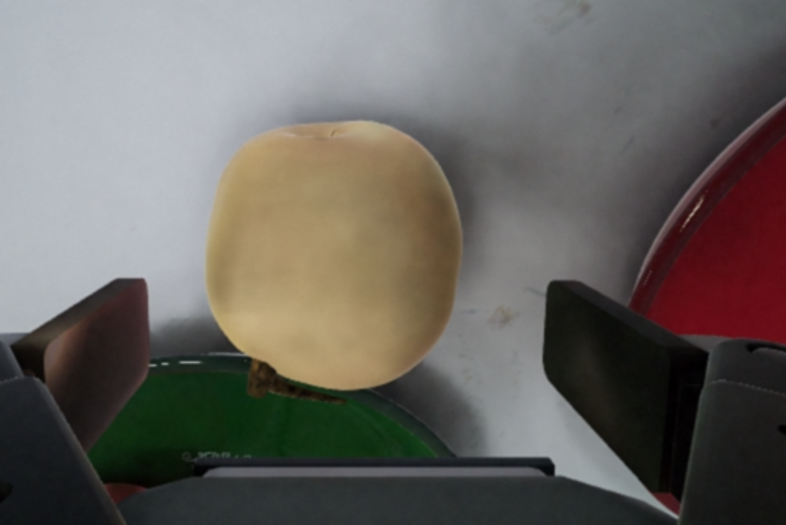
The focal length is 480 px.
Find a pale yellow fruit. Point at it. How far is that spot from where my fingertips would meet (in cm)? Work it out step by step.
Where the fingertips would meet: at (346, 304), depth ~ 11.6 cm
Pale yellow fruit: at (340, 201), depth ~ 12.0 cm
Ahead = object depth - fingertip depth = 12.0 - 11.6 = 0.4 cm
Right of the fingertips ~ -0.1 cm
Down from the fingertips ~ -2.5 cm
Distance = sqrt(ahead**2 + right**2 + down**2) = sqrt(0.4**2 + (-0.1)**2 + (-2.5)**2) = 2.5 cm
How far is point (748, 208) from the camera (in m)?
0.177
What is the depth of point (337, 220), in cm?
12.0
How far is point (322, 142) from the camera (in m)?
0.125
